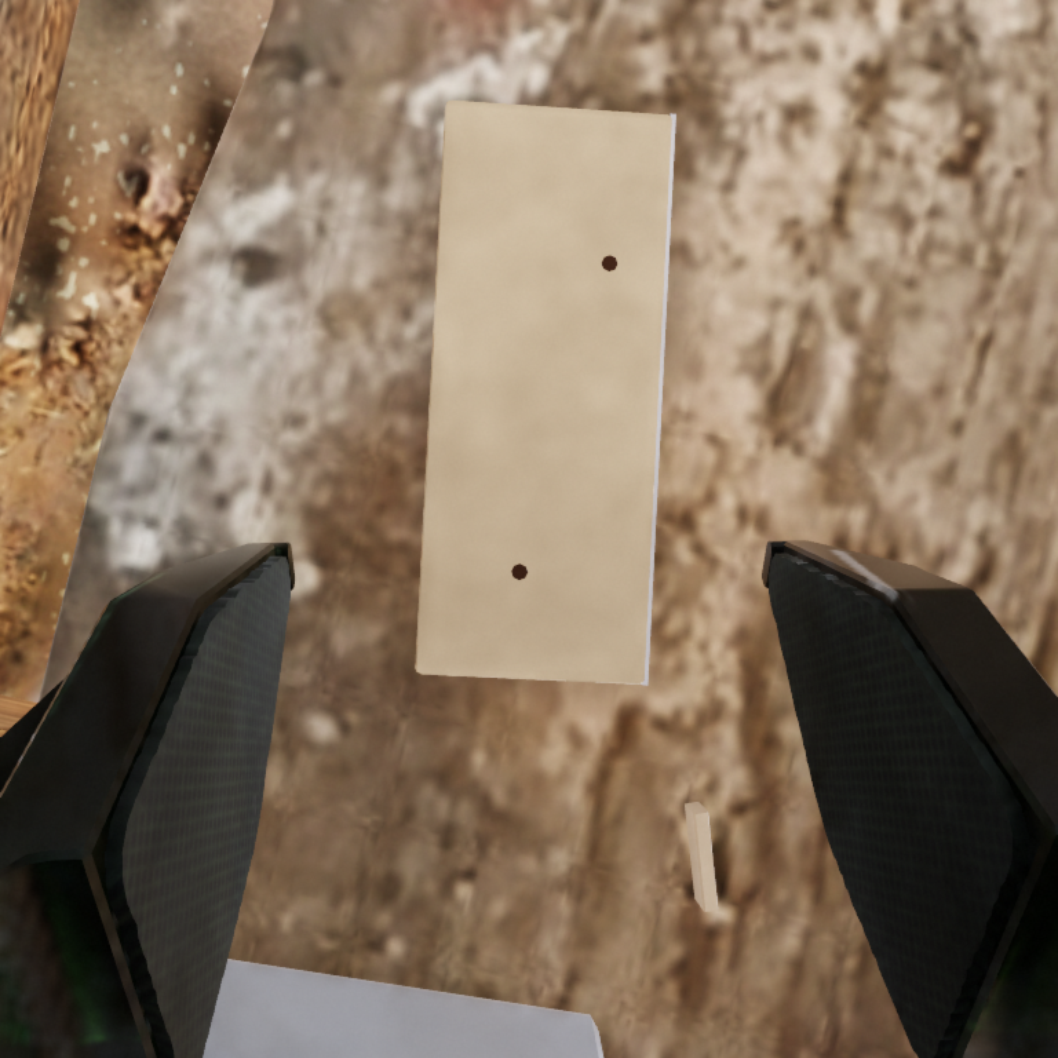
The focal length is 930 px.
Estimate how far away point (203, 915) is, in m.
0.07
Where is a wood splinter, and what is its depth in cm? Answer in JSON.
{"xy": [700, 868], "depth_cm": 12.1}
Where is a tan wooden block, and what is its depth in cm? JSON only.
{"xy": [500, 564], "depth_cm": 11.3}
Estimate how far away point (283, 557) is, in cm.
10.0
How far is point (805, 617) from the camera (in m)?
0.10
